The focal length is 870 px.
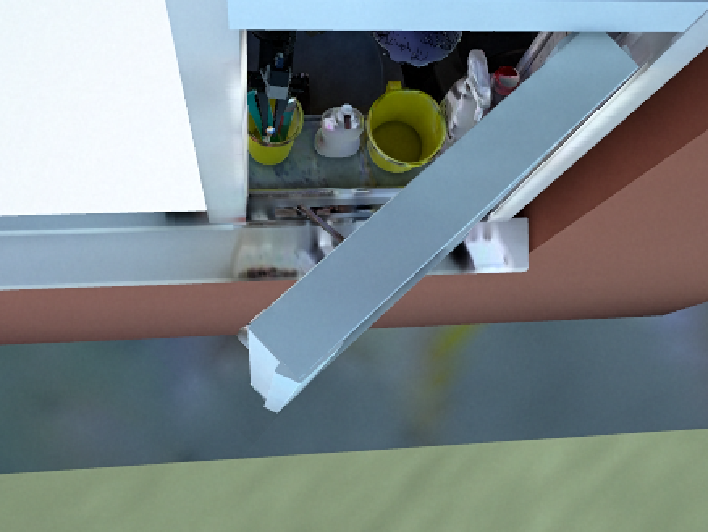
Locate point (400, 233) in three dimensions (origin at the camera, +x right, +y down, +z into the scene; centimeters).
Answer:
(4.3, -3.0, 81.5)

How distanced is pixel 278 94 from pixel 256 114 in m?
0.198

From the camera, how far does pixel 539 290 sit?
84.62 inches

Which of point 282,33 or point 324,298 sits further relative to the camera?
point 282,33

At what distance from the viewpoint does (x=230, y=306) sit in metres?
2.119

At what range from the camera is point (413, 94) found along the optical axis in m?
1.593

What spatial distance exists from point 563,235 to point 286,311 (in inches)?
34.35

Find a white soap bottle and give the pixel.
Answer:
[328, 133]

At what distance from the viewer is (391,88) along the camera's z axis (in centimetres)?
158.1

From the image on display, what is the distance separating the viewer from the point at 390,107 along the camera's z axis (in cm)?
163.6

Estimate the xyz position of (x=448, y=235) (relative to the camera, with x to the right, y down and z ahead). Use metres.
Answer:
(0.089, -0.029, 0.820)

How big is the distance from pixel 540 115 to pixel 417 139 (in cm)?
84.9

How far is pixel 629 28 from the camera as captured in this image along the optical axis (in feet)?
2.869

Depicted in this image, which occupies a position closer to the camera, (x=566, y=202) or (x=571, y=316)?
(x=566, y=202)

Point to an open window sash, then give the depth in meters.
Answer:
(388, 254), 0.810 meters

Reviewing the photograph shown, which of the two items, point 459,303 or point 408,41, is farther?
point 459,303

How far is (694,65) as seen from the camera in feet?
3.408

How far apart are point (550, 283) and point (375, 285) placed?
1.335 metres

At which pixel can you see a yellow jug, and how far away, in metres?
[391,146], 1.689 metres

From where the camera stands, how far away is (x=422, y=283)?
195.8cm
